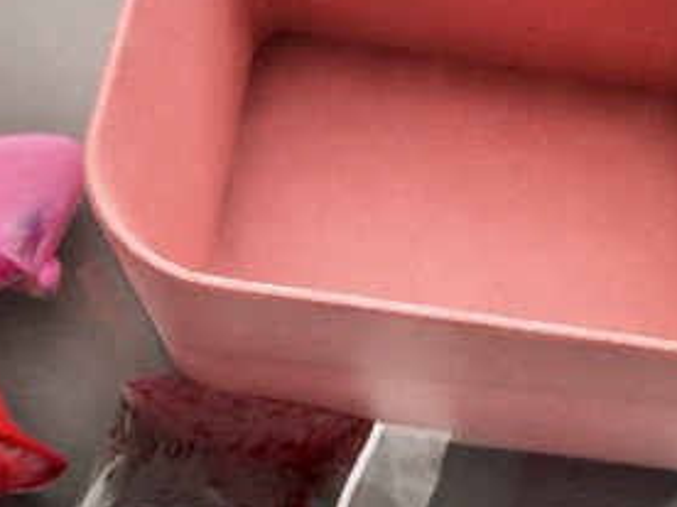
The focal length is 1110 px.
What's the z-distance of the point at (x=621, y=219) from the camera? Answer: About 316 mm.
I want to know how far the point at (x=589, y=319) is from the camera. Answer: About 302 mm.
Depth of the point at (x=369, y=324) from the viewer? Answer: About 190 mm.
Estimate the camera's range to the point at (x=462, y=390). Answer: About 228 mm.
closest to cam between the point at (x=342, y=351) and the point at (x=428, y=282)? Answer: The point at (x=342, y=351).
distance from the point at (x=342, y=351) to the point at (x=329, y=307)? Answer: About 27 mm.
